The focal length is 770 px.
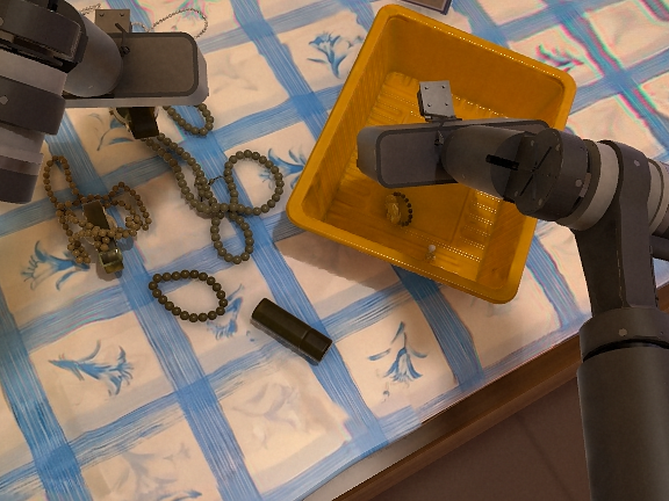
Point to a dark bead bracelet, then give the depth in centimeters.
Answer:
(152, 287), 69.1 centimeters

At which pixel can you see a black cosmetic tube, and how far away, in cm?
(274, 322), 67.6 cm

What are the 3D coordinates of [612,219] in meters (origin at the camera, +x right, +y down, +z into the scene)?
(0.165, -0.018, 0.449)

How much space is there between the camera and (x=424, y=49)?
31.60 inches

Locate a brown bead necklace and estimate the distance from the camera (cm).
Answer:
[137, 226], 69.1 cm

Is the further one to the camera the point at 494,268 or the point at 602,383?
the point at 494,268

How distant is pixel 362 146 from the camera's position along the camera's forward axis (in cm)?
63.9

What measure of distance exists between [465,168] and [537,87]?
0.29 metres

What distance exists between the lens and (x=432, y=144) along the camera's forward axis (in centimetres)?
60.1

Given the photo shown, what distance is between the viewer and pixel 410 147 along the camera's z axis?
598 millimetres

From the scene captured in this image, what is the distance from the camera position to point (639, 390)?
381 millimetres

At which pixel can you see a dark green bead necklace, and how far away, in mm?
(234,201), 737 mm

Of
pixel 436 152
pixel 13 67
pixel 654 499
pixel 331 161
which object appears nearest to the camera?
pixel 654 499

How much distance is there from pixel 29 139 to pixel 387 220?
0.41 metres

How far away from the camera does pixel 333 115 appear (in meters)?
0.72

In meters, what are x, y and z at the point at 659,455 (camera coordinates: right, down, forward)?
(0.155, 0.098, 0.362)

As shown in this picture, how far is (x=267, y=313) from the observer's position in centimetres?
67.8

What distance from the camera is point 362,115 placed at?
0.79 meters

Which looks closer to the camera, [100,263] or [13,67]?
[13,67]

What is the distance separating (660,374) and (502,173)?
174 millimetres

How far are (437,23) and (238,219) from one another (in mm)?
288
